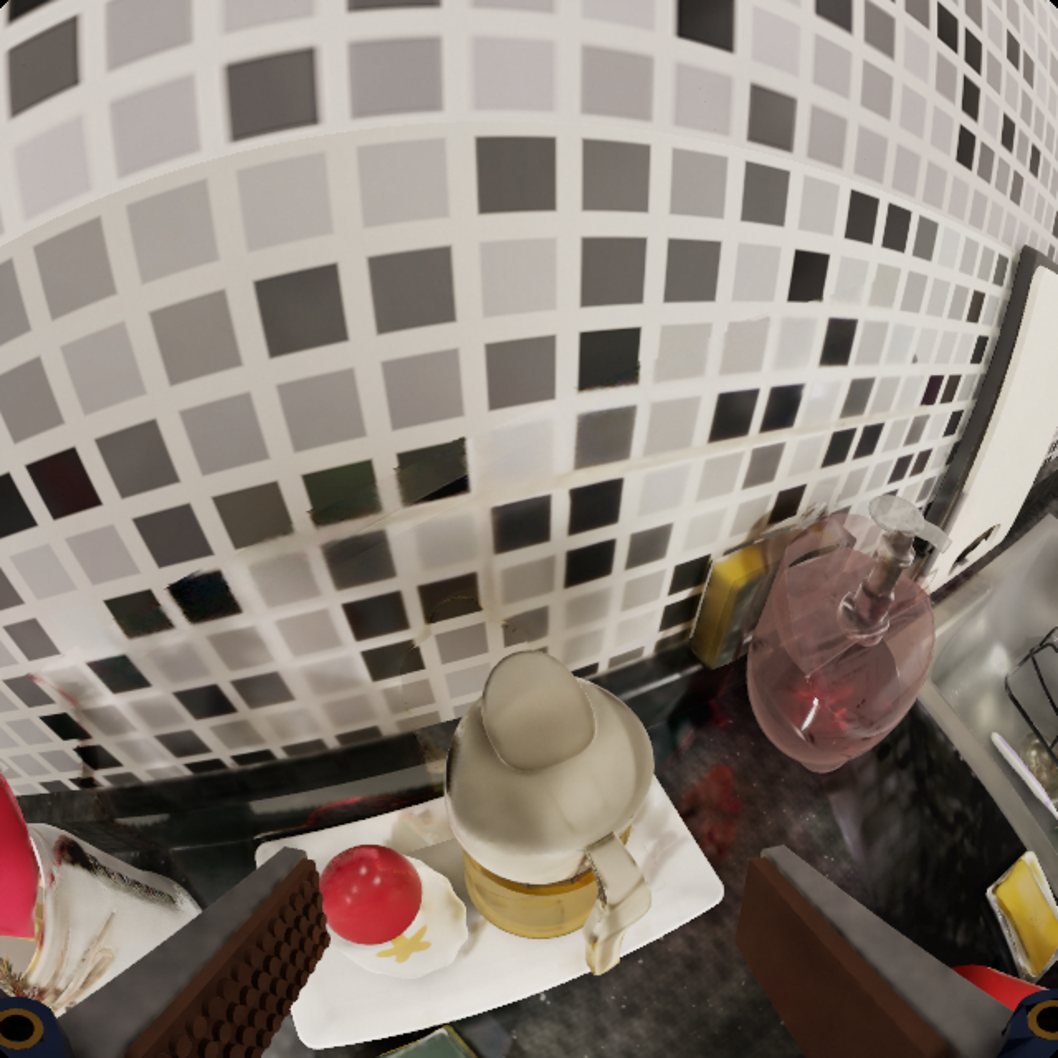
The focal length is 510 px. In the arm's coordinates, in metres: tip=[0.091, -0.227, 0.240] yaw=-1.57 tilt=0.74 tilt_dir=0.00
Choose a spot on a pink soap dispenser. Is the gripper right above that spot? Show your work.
Pink soap dispenser: pixel (822, 714)
Spot straight below the gripper: (531, 942)
Error right in the picture ≈ 0.147 m
Error up in the picture ≈ 0.086 m
Picture right, in the arm's axes = (cos(yaw), sin(yaw)) = (cos(-1.57), sin(-1.57)) = (0.001, -1.000)
Picture up, in the arm's axes = (-sin(yaw), cos(yaw)) = (1.000, 0.001)
Move = error right * picture right + error up * picture up = 0.147 * (0.001, -1.000) + 0.086 * (1.000, 0.001) = (0.086, -0.147) m
New position = tip + move = (0.091, -0.227) + (0.086, -0.147) = (0.177, -0.374) m
Distance to move = sqrt(0.086^2 + (-0.147)^2) = 0.170 m
Lined up (within 0.02 m)? 0.170 >= 0.02, so no
